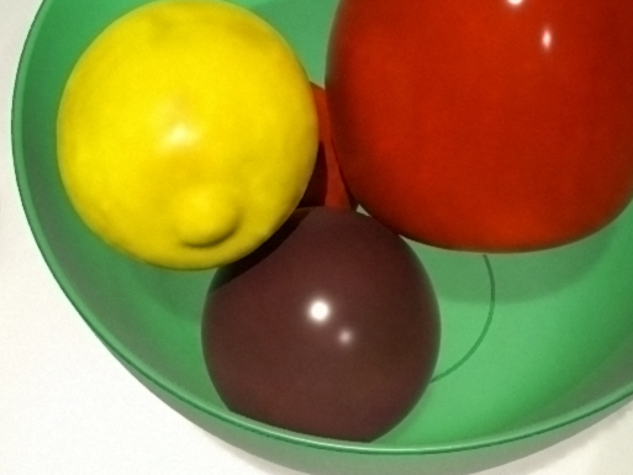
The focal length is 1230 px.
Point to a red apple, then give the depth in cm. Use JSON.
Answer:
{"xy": [463, 88], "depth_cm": 23.8}

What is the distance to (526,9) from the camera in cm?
23.3

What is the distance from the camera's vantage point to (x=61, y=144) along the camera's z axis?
0.242 meters

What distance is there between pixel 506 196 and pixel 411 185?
0.019 meters

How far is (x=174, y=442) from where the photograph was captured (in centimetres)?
29.3

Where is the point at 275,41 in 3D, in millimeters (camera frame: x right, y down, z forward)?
(-8, -39, 247)

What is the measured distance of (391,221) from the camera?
0.264 meters

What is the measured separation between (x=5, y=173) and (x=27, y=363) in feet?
0.190

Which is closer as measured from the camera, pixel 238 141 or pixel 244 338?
pixel 238 141

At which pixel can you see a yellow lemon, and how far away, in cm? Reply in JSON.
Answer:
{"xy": [154, 161], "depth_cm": 22.7}

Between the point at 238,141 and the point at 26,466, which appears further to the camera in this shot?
the point at 26,466

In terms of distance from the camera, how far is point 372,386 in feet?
0.834

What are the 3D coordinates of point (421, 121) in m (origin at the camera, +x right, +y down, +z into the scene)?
(0.021, -0.023, 0.244)

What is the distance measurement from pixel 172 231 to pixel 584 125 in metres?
0.082

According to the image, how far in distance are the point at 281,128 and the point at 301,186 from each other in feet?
0.053

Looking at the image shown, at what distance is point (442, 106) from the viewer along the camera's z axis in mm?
241

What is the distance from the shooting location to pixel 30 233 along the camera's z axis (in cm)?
32.2

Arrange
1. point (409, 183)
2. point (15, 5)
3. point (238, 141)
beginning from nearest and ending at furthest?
1. point (238, 141)
2. point (409, 183)
3. point (15, 5)

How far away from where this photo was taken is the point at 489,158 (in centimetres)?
24.2
